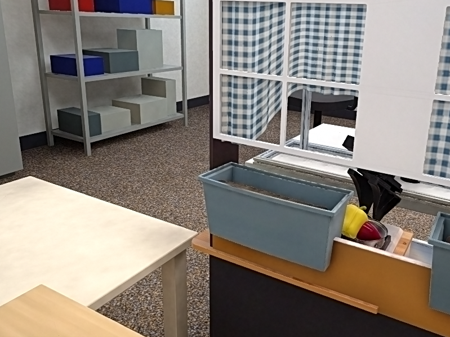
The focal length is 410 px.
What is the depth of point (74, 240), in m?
0.884
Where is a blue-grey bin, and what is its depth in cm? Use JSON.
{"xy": [252, 223], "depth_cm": 70.7}
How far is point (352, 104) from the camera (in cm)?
269.6
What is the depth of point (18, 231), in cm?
90.9
